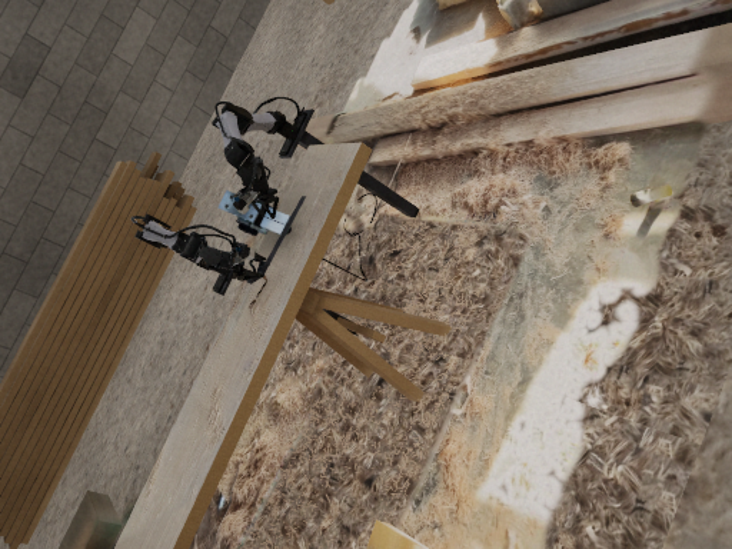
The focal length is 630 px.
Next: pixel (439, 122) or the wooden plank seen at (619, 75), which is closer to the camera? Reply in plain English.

Between pixel (439, 122) and the wooden plank seen at (619, 75), the one closer to the camera is the wooden plank seen at (619, 75).

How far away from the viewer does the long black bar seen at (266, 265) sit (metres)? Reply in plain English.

The camera is separated from the long black bar seen at (266, 265) by 2.12 m.

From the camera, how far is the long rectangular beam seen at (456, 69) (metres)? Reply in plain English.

The range from the camera to the long rectangular beam seen at (456, 69) is 3.10 m.

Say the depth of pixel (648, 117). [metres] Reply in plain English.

From where the picture was taken, pixel (648, 117) is about 2.15 m away.

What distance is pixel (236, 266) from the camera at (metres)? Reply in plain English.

Pixel (236, 266) sits 2.06 m from the camera.

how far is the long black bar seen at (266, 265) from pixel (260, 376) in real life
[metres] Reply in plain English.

Straight-line distance, pixel (260, 376) to the long black bar seen at (266, 265): 0.37 m.

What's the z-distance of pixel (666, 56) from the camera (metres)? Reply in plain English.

Looking through the camera, pixel (666, 56) is about 2.11 m away.

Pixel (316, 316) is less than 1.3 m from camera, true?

No.

